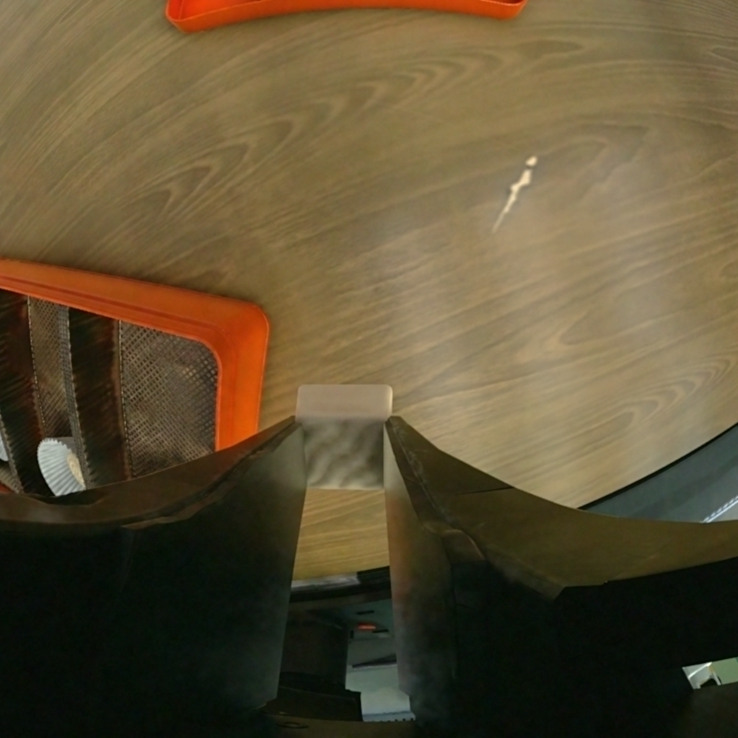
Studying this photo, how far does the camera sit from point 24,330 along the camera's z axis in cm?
18.8

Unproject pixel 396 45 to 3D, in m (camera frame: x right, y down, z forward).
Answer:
(0.014, -0.169, 0.135)

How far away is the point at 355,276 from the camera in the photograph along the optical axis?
181mm

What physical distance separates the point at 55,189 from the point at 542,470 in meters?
0.391

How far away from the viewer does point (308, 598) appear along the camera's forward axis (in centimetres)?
27.4

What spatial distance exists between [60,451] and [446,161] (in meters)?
0.352

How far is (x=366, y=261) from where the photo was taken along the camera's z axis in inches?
7.02

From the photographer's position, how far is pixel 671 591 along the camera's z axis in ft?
0.048

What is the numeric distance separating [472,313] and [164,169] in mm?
192

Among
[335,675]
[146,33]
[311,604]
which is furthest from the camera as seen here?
[311,604]

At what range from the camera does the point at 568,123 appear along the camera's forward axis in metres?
0.144

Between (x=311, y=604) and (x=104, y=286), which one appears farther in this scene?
(x=311, y=604)

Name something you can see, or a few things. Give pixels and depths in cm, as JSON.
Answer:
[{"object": "orange box", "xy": [136, 304], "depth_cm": 14.5}]

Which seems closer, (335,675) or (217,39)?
(217,39)

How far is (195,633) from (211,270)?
18.6cm

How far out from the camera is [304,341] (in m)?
0.194

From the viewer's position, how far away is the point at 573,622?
0.015 m

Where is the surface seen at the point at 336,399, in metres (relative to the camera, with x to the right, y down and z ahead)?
(-0.009, 0.008, 0.097)
